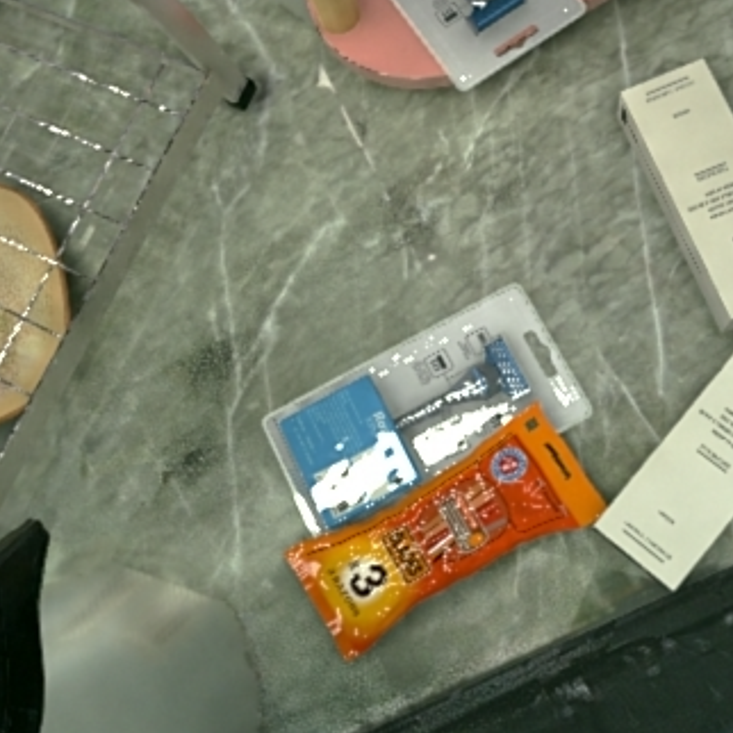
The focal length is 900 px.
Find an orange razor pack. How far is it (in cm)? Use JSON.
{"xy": [388, 552], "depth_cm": 54.7}
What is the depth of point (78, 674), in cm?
59.5
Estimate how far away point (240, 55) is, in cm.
68.1
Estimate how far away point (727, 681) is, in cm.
51.6
